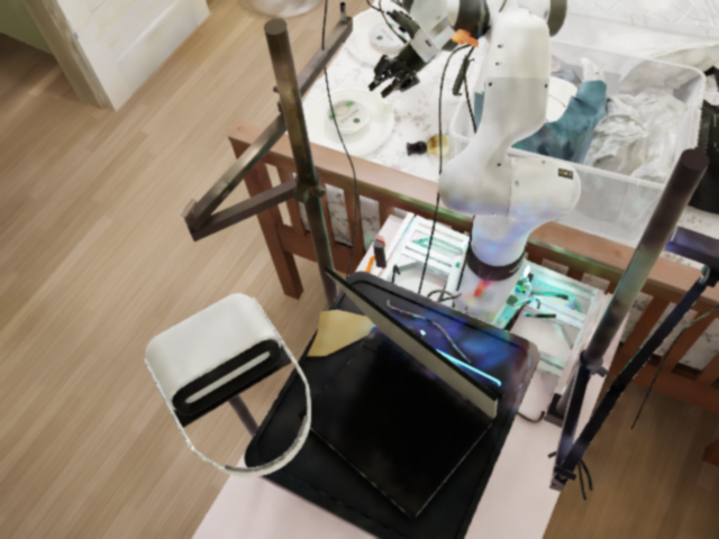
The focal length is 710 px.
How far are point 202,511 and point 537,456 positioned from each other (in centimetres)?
123.9

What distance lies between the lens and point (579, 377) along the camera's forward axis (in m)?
1.200

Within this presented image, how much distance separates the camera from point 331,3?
3390mm

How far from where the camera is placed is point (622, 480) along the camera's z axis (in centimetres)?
220.4

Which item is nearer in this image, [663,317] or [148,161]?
[663,317]

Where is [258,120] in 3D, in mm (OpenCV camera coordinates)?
(-433, -641, 3051)

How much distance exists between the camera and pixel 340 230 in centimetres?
203.9

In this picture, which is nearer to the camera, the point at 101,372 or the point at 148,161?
the point at 101,372

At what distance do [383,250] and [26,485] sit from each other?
60.74 inches

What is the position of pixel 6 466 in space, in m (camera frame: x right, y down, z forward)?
(-1.178, 0.657, 2.363)

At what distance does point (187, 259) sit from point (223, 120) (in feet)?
2.302

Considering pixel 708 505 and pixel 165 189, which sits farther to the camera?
pixel 165 189

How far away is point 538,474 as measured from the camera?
1422 mm

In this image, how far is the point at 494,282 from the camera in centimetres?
147.2

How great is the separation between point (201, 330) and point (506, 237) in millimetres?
628

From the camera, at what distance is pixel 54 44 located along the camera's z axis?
9.423 ft

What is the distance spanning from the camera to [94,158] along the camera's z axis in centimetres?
300.8
